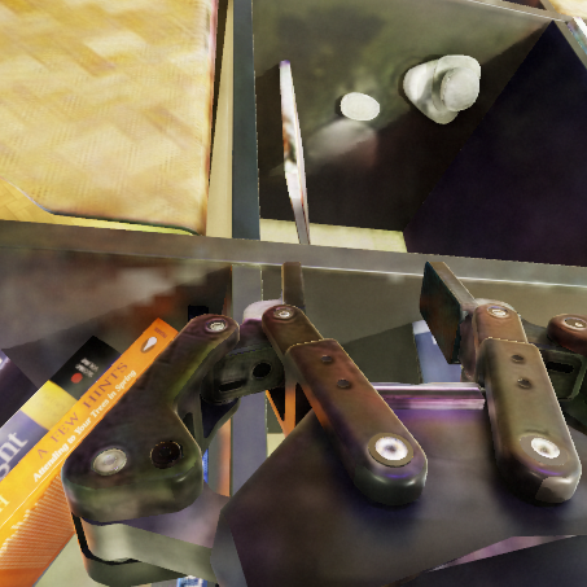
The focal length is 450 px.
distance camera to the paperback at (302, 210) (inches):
18.2
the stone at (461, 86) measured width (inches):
1.7
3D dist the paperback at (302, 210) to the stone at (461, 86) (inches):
9.3
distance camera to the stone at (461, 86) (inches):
19.7
